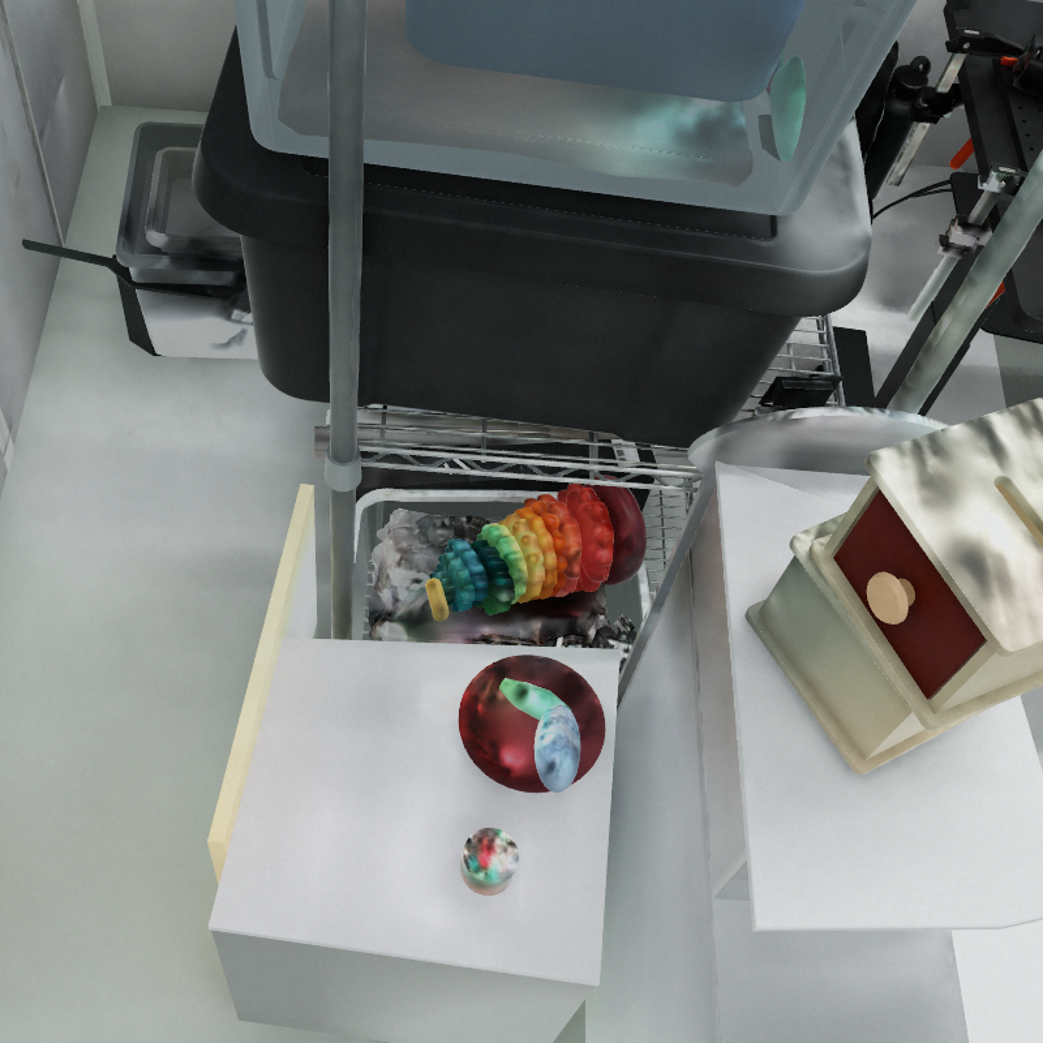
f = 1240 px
1. Can the hand, opened 20cm, get around the rainbow toy located at [501, 562]?
yes
2. how long is the rainbow toy located at [501, 562] actually, not in the image
Answer in cm. Number only.
29
3. Need the closer of the rainbow toy located at [501, 562] and the wooden box located at [799, 612] to the camera.
wooden box
